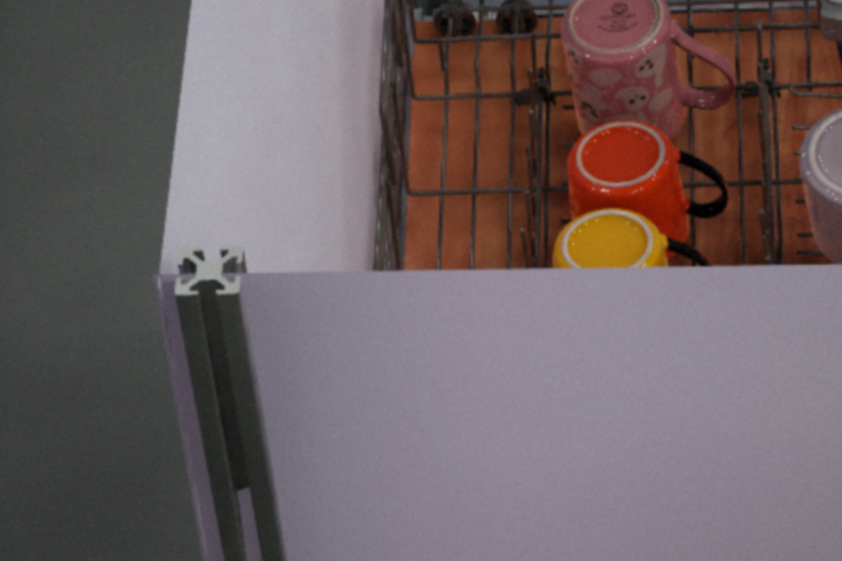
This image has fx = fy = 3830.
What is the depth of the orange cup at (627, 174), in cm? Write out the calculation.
Actual span ≈ 13.1 cm
Endpoints: (567, 161), (728, 196)
Span in the image = √((728 − 567)² + (196 − 161)²) = 165 px
Depth = focal length × actual span ÷ span in the image = 3830 × 13.1 ÷ 165 = 304.1 cm
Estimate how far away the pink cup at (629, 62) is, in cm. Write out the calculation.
Actual span ≈ 11.3 cm
Endpoints: (569, 73), (710, 48)
Span in the image = √((710 − 569)² + (73 − 48)²) = 143 px
Depth = focal length × actual span ÷ span in the image = 3830 × 11.3 ÷ 143 = 302.7 cm
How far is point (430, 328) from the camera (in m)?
1.79
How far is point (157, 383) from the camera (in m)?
3.98
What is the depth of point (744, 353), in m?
1.80
